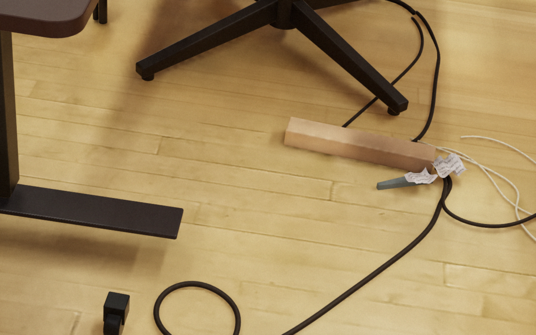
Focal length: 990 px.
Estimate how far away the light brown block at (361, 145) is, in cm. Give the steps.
Physical span ≈ 27.9 cm
Edges: (286, 130), (434, 161)
Span in the image = √((434 − 286)² + (161 − 130)²) = 151 px
Distance = focal length × physical span ÷ span in the image = 990 × 27.9 ÷ 151 = 182.9 cm
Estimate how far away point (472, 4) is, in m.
2.383
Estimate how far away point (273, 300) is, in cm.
155.1
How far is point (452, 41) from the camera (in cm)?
223.6
